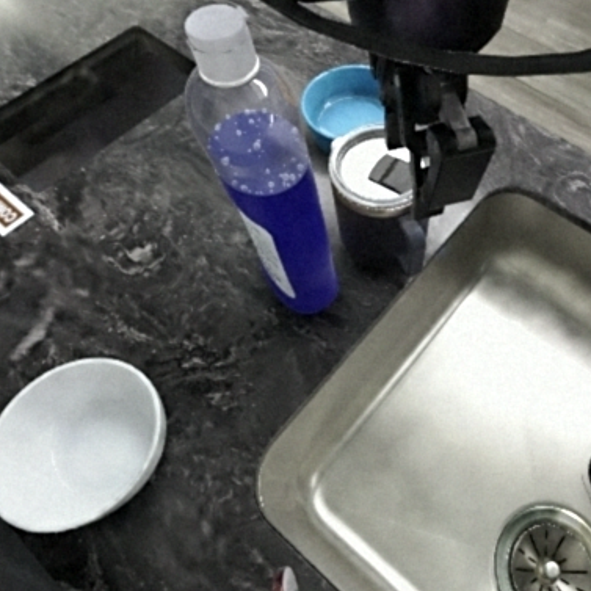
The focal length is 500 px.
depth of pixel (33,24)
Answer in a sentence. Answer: The picture puts pixel (33,24) at a depth of 71cm.
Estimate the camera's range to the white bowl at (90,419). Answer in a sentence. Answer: The white bowl at (90,419) is at a depth of 46cm.
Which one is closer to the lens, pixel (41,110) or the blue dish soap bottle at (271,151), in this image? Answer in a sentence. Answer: In this photo, of pixel (41,110) and the blue dish soap bottle at (271,151), the one closer to the camera is the blue dish soap bottle at (271,151).
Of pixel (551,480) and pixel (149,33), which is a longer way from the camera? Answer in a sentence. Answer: Of the two, pixel (551,480) and pixel (149,33), the farther is pixel (149,33).
